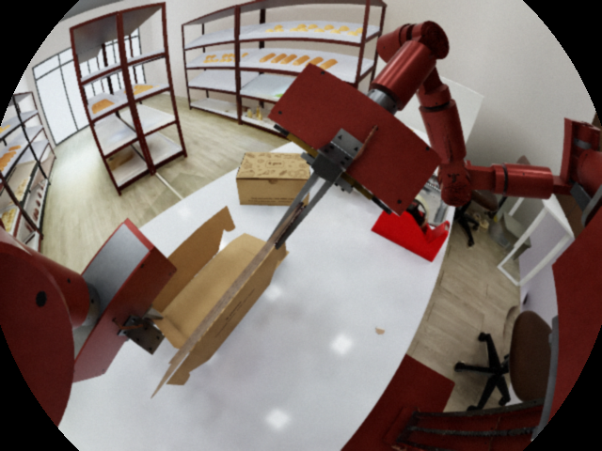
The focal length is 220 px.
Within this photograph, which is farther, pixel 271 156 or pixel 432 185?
pixel 432 185

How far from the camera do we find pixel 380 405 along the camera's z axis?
0.592 meters

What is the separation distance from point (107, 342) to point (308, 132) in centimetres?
27.6

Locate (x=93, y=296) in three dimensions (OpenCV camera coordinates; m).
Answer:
(-0.154, 0.053, 0.103)

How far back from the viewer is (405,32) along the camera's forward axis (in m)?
0.165

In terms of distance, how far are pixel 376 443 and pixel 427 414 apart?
0.226m

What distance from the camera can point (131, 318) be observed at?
5.83 inches

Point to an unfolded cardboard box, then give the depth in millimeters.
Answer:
(200, 295), 338 millimeters

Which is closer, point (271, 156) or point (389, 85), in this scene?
point (389, 85)

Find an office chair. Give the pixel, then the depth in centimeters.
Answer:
[521,328], 56.6 centimeters

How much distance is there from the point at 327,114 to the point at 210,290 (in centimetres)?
32.6

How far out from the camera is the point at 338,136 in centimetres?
18.6

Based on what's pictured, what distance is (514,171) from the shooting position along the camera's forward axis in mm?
253

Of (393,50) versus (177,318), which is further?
(177,318)

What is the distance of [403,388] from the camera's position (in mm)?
632

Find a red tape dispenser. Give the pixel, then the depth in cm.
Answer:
(401, 234), 43.5 cm

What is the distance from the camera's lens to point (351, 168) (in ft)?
0.630

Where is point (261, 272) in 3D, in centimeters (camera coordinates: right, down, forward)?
(-5.7, 6.8, 30.8)

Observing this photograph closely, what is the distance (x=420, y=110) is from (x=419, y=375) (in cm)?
94.8

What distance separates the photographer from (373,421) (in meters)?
0.547
